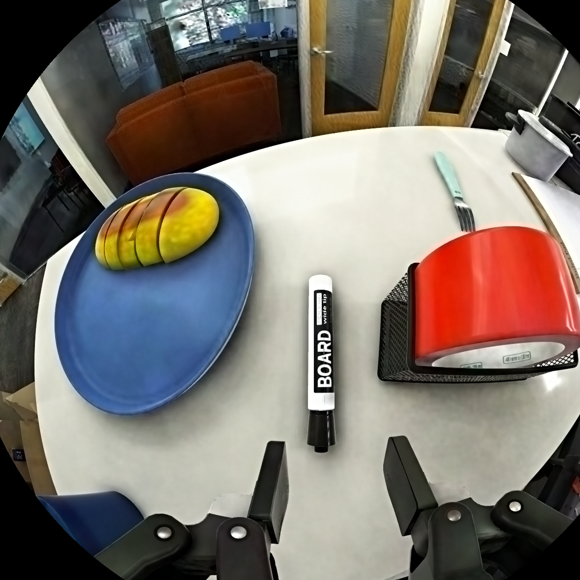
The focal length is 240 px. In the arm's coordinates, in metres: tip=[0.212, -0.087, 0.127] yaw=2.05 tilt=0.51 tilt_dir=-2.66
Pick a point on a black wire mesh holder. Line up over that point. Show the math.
Black wire mesh holder: at (542, 370)
Where the gripper would land: (330, 435)
Gap right in the picture ≈ 0.128 m
Gap up in the picture ≈ 0.023 m
Picture right, in the arm's axes = (cos(yaw), sin(yaw)) = (cos(2.05), sin(2.05)) = (-0.461, 0.887)
Picture up, in the arm's axes = (-sin(yaw), cos(yaw)) = (-0.887, -0.461)
Move = gap right × picture right + gap up × picture up = 0.128 × (-0.461, 0.887) + 0.023 × (-0.887, -0.461) = (-0.079, 0.103) m
Goal = tip + move = (0.212, -0.087) + (-0.079, 0.103) = (0.133, 0.016) m
Length of the move = √((-0.079)² + 0.103²) = 0.130 m
Already lined up (within 0.02 m)? 0.130 ≥ 0.02, so no
